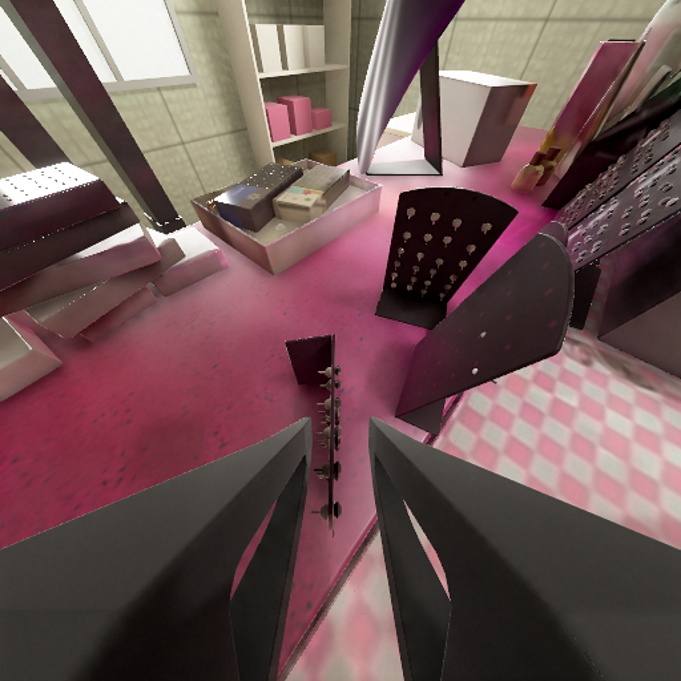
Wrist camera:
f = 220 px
measured depth of the black earring display stand @ (321, 358):
129 mm.
the white case @ (80, 309) observed depth:
149 mm.
direct distance the black earring display stand @ (321, 358)–the dark case @ (32, 264):
180 mm.
